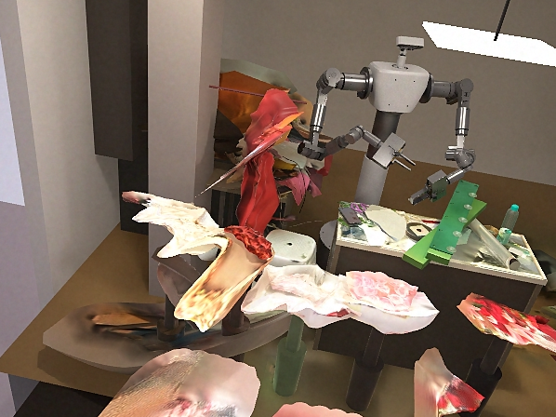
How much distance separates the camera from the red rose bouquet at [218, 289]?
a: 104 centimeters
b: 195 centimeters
b
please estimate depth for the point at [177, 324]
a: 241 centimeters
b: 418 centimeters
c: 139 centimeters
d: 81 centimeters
a
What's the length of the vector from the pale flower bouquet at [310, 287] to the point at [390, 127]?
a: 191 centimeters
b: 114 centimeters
b
